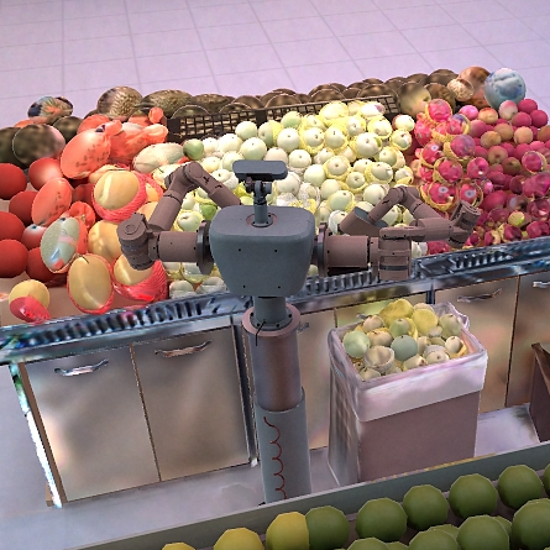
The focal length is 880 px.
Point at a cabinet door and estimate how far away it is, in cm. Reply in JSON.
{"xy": [204, 377], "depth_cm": 344.6}
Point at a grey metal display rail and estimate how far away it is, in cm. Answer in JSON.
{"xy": [147, 310], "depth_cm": 321.9}
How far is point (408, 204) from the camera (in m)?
3.010
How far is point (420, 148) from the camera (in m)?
3.713
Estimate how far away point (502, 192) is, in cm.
369.3
